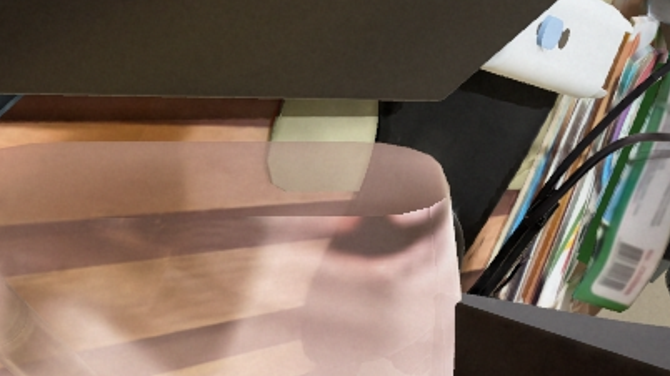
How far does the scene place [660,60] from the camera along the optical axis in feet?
1.88

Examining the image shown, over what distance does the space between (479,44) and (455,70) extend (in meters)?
0.01

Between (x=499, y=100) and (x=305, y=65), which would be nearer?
(x=305, y=65)

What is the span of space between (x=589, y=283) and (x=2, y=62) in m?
0.41

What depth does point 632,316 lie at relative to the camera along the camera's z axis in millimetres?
932

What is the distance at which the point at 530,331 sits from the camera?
68 mm

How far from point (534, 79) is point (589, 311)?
0.25m

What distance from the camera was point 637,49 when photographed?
0.56m

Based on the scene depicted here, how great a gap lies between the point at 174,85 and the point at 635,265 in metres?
0.35

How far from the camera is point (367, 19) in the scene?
0.30 metres

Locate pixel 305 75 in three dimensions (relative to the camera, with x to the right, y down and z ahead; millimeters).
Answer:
(-7, -28, 314)

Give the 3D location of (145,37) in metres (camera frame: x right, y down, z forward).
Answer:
(-0.037, -0.029, 0.246)

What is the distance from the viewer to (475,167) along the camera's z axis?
49.8 centimetres

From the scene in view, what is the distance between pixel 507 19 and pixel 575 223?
0.752 feet

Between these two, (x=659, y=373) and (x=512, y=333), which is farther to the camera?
(x=512, y=333)

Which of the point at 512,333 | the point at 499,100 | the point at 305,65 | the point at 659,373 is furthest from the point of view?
the point at 499,100

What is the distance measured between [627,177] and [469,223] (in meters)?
0.09

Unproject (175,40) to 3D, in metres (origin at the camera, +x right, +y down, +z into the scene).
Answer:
(-0.032, -0.030, 0.255)

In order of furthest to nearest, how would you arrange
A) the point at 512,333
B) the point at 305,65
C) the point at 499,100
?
the point at 499,100 > the point at 305,65 > the point at 512,333

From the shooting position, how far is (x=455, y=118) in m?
0.46

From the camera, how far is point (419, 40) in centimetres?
34.0

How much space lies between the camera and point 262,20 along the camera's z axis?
0.27 metres

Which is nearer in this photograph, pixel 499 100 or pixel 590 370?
pixel 590 370
